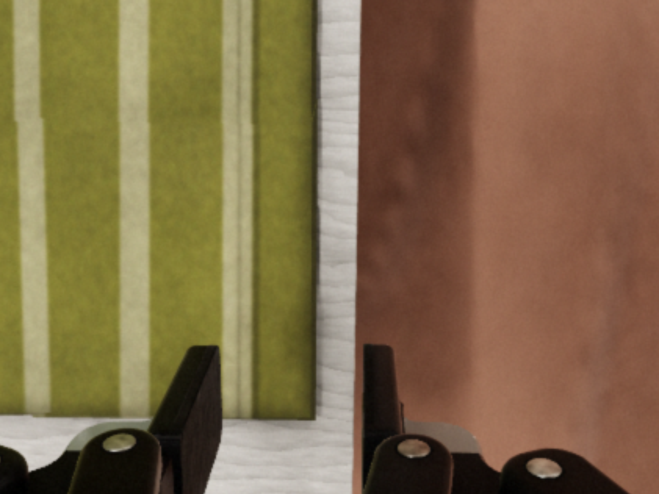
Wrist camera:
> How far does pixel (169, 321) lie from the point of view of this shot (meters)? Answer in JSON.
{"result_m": 0.204}
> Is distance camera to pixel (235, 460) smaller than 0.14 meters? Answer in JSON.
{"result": false}
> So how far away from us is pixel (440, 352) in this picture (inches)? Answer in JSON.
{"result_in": 12.3}
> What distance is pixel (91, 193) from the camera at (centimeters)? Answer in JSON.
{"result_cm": 20.3}
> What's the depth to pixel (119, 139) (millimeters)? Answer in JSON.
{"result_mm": 202}
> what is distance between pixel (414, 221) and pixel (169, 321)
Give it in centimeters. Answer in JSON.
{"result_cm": 13.0}
